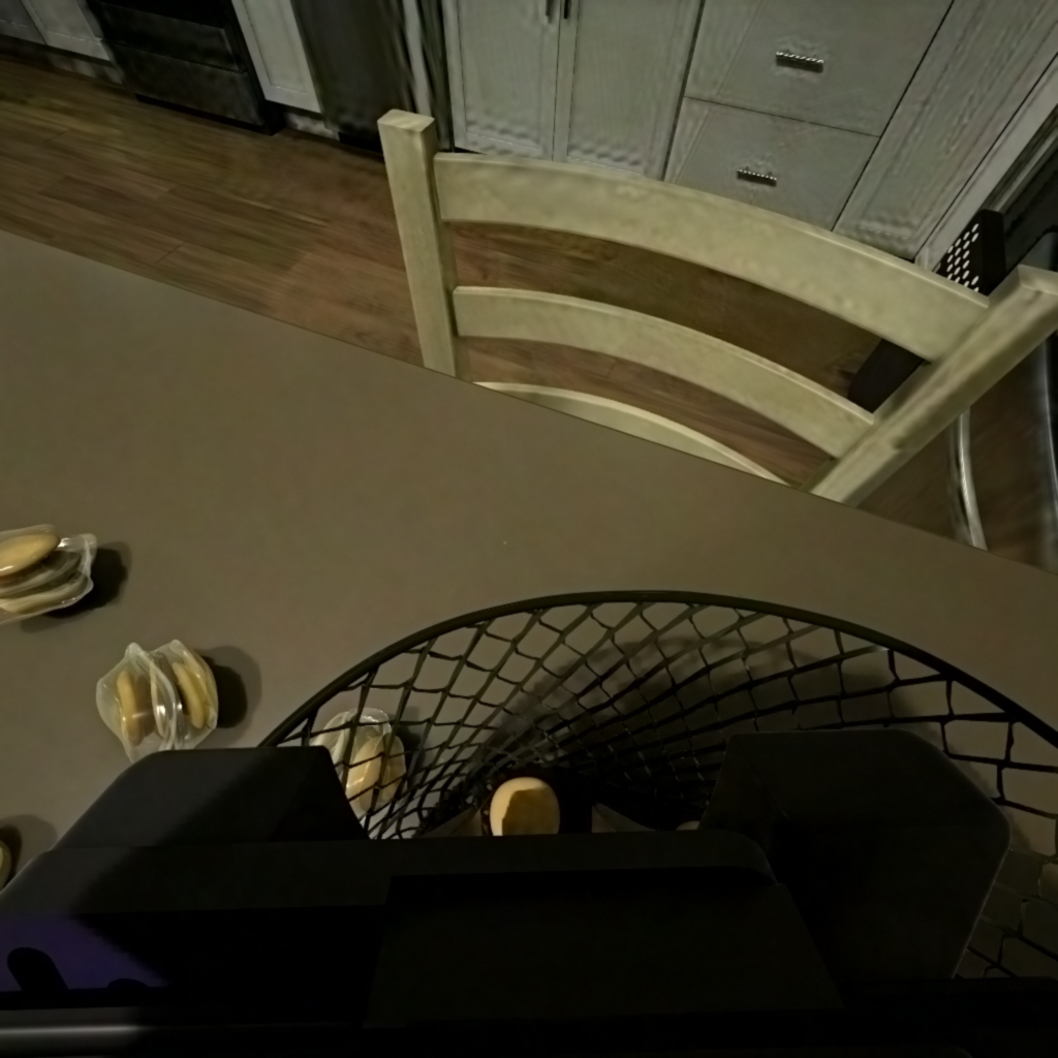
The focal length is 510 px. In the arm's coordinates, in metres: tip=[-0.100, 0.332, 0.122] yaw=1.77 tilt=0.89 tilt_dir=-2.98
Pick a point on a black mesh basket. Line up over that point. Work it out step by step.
Black mesh basket: pixel (559, 779)
Going straight down, the gripper lands at: (534, 819)
Error right in the image ≈ 0.010 m
Error up in the image ≈ 0.012 m
Image right, in the arm's axes = (cos(yaw), sin(yaw)) = (cos(1.77), sin(1.77)) = (-0.198, 0.980)
Image up, in the arm's axes = (-sin(yaw), cos(yaw)) = (-0.980, -0.198)
Move = error right × image right + error up × image up = 0.010 × (-0.198, 0.980) + 0.012 × (-0.980, -0.198) = (-0.014, 0.007) m
New position = tip + move = (-0.100, 0.332) + (-0.014, 0.007) = (-0.114, 0.339) m
Distance to move = √((-0.014)² + 0.007²) = 0.016 m
Lined up already (within 0.02 m)? 0.016 < 0.02, so yes
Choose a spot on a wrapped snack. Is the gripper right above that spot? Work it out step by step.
Wrapped snack: pixel (144, 698)
Going straight down, the gripper lands at: (534, 819)
Error right in the image ≈ -0.131 m
Error up in the image ≈ 0.040 m
Image right, in the arm's axes = (cos(yaw), sin(yaw)) = (cos(1.77), sin(1.77)) = (-0.198, 0.980)
Image up, in the arm's axes = (-sin(yaw), cos(yaw)) = (-0.980, -0.198)
Move = error right × image right + error up × image up = -0.131 × (-0.198, 0.980) + 0.040 × (-0.980, -0.198) = (-0.013, -0.136) m
New position = tip + move = (-0.100, 0.332) + (-0.013, -0.136) = (-0.113, 0.196) m
Distance to move = √((-0.013)² + (-0.136)²) = 0.137 m
Lined up (within 0.02 m)? 0.137 ≥ 0.02, so no
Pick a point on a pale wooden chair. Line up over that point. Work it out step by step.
Pale wooden chair: pixel (904, 313)
Going straight down, the gripper lands at: (534, 819)
Error right in the image ≈ 0.261 m
Error up in the image ≈ 0.288 m
Image right, in the arm's axes = (cos(yaw), sin(yaw)) = (cos(1.77), sin(1.77)) = (-0.198, 0.980)
Image up, in the arm's axes = (-sin(yaw), cos(yaw)) = (-0.980, -0.198)
Move = error right × image right + error up × image up = 0.261 × (-0.198, 0.980) + 0.288 × (-0.980, -0.198) = (-0.334, 0.199) m
New position = tip + move = (-0.100, 0.332) + (-0.334, 0.199) = (-0.434, 0.531) m
Distance to move = √((-0.334)² + 0.199²) = 0.389 m
Lined up already (within 0.02 m)? 0.389 ≥ 0.02, so no
